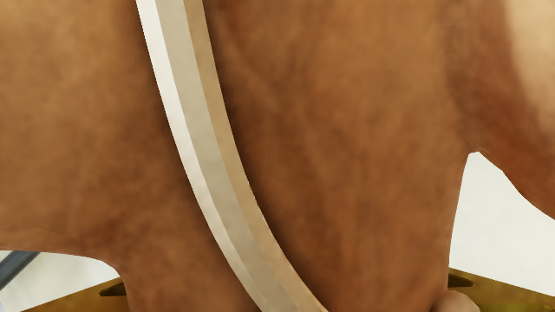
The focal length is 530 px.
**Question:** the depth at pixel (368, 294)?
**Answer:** 5.4 cm

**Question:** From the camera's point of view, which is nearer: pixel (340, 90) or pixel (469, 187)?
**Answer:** pixel (340, 90)

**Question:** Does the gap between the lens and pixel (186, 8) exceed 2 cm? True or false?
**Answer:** true

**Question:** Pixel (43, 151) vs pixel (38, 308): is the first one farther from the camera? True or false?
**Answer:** false

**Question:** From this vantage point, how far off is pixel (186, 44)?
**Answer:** 3.2 cm

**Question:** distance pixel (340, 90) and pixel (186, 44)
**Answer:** 1.4 cm

